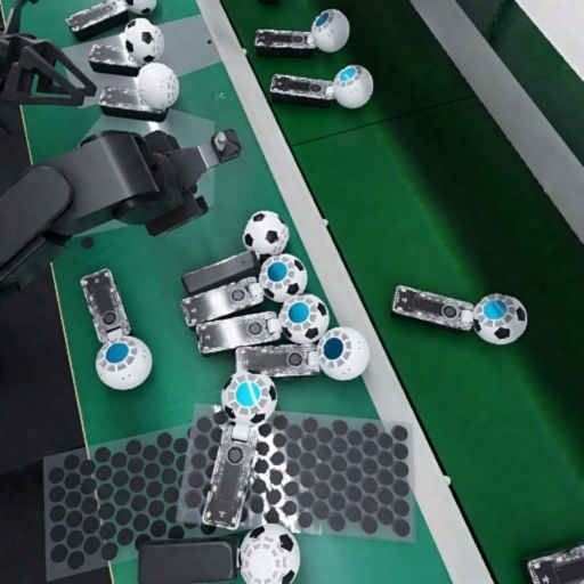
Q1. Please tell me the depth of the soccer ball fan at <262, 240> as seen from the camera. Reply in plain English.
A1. Its depth is about 64.9 centimetres.

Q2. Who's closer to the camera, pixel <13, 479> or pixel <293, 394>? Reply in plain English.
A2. Pixel <293, 394> is closest.

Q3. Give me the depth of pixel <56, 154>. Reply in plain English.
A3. About 77.1 centimetres from the camera.

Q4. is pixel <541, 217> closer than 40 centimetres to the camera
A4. no

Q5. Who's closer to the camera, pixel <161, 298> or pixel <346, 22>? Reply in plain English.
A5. I'd say pixel <161, 298>.

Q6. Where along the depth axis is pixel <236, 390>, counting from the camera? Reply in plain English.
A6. Close to 55.1 centimetres.

